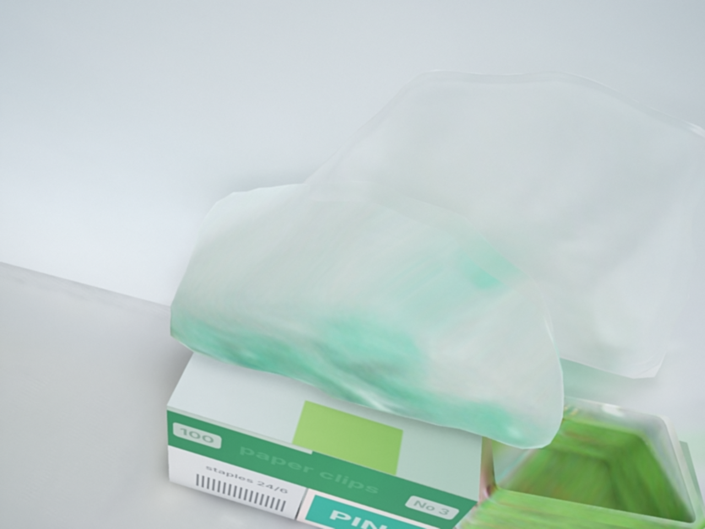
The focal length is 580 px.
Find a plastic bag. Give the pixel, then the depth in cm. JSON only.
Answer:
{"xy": [531, 239], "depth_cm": 33.1}

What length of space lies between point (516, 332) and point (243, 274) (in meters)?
0.157

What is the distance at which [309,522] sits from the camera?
0.389 metres

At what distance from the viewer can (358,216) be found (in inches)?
12.58

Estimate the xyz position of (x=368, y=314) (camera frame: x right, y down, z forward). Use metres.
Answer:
(0.008, 0.024, 0.274)

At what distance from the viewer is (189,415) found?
0.320 meters

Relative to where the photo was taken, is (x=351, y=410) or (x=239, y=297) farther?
(x=351, y=410)

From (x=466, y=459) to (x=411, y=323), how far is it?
10.9cm

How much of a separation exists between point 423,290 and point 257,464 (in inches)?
5.94

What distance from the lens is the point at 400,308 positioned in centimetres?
27.8

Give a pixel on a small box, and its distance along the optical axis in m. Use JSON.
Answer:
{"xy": [248, 482], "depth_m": 0.365}

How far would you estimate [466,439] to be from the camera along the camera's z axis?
343 millimetres

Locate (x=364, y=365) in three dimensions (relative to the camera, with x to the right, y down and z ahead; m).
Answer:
(0.006, 0.052, 0.298)

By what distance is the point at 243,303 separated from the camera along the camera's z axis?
0.288 meters

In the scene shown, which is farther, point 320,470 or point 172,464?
point 172,464

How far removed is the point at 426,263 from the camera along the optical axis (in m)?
0.306

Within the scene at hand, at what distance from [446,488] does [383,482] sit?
0.116ft

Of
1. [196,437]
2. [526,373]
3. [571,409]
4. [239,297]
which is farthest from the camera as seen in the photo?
[571,409]

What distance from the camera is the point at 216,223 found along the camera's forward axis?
33.9 cm
